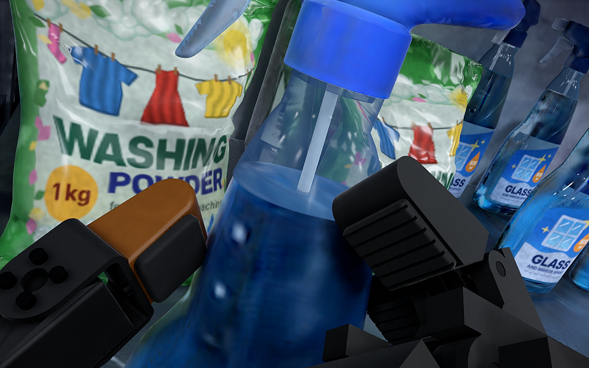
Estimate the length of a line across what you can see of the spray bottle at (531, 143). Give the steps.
Real size ≈ 22.2 cm
Edges: (491, 211), (575, 70)
Apparent size = √((575 - 491)² + (211 - 70)²) = 164 px
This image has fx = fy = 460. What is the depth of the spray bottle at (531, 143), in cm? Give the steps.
Depth = focal length × real size / apparent size = 460 × 22.2 / 164 = 62.3 cm
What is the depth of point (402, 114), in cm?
39.9
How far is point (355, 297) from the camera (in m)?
0.142
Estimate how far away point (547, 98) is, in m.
0.639
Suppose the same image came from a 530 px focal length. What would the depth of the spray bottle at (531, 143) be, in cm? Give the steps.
Depth = focal length × real size / apparent size = 530 × 22.2 / 164 = 71.7 cm
